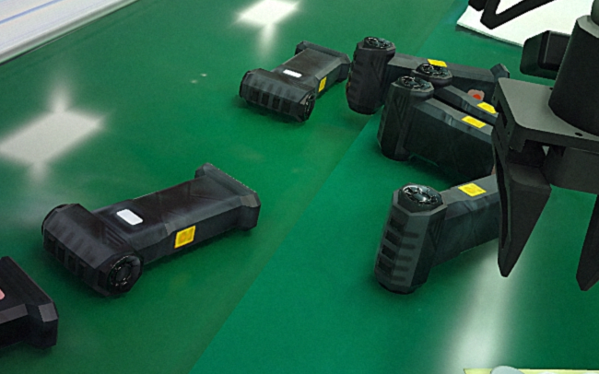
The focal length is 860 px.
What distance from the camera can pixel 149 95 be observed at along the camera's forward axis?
0.849 meters

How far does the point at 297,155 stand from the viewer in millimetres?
796

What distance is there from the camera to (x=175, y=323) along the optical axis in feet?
1.826

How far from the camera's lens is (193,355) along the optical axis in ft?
1.752

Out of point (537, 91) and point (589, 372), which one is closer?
point (537, 91)

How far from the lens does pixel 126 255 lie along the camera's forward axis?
0.554 m

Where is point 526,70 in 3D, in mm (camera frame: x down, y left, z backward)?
(-71, -138, -523)

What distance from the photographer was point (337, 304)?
57.7 cm

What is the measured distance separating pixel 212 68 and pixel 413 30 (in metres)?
0.368

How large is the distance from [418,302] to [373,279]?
0.118 feet

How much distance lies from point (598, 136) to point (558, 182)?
2.9cm

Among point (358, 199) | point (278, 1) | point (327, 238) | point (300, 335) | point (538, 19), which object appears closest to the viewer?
point (300, 335)

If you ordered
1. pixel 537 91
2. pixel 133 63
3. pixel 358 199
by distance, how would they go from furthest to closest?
pixel 133 63 → pixel 358 199 → pixel 537 91

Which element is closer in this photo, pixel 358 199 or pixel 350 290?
pixel 350 290

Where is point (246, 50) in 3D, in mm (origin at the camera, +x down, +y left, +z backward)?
(-161, 62, -1007)

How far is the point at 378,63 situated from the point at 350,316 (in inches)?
13.18

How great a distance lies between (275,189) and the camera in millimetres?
733

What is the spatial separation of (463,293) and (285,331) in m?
0.147

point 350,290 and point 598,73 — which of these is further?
point 350,290

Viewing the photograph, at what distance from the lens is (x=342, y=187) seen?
72.0 centimetres

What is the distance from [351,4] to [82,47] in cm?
46.3

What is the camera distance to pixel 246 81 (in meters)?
0.850

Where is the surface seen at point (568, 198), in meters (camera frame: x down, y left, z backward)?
(0.010, -0.243, -0.780)
